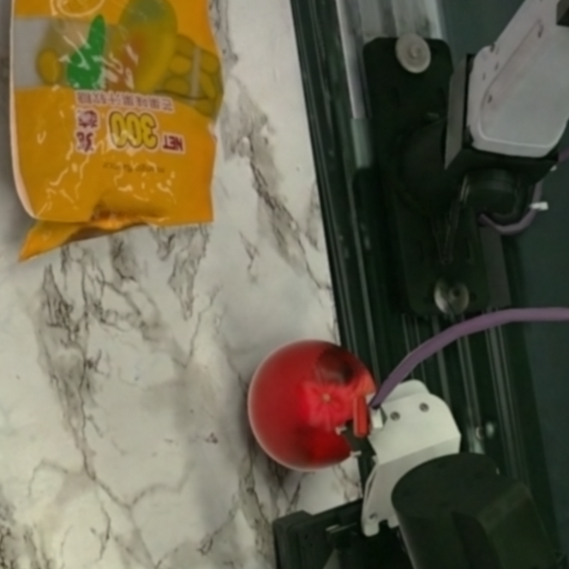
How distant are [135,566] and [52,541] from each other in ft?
0.19

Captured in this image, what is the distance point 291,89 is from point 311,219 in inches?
3.67

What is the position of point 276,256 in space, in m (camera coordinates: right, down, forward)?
(-0.006, -0.019, 1.167)

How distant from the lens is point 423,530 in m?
0.86

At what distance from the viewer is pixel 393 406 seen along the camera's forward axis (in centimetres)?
96.5

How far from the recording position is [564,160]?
1.31 metres

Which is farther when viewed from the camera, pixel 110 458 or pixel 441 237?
pixel 441 237

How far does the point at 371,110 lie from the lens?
1.22 meters

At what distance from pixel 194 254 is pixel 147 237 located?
3.4 centimetres

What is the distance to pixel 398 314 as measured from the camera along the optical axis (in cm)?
120.8

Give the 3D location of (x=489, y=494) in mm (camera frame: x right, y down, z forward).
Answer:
(102, 104, 856)

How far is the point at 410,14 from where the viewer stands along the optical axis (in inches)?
50.05

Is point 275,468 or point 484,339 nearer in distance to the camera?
point 275,468

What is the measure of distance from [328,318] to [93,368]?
0.593 feet

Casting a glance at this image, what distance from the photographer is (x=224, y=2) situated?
118.7 centimetres

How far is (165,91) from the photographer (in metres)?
1.06

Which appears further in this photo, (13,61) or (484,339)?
(484,339)

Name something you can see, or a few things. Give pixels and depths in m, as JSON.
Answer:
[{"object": "orange snack bag", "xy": [87, 127], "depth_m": 1.029}]
